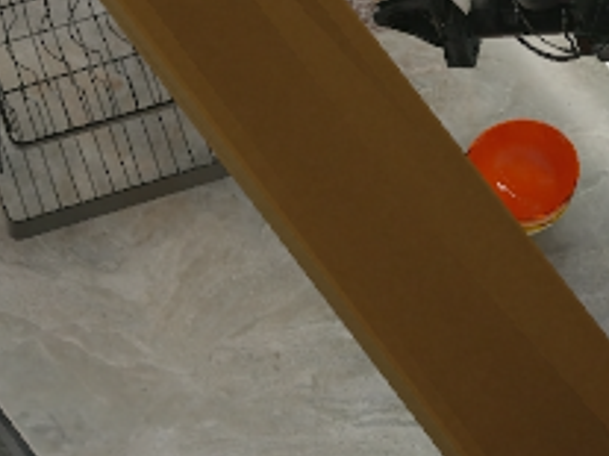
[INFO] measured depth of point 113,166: 13.5 feet
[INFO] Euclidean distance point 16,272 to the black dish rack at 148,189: 0.5 feet
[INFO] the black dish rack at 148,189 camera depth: 13.3 feet
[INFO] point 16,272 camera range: 13.4 feet
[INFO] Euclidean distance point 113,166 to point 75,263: 0.4 feet
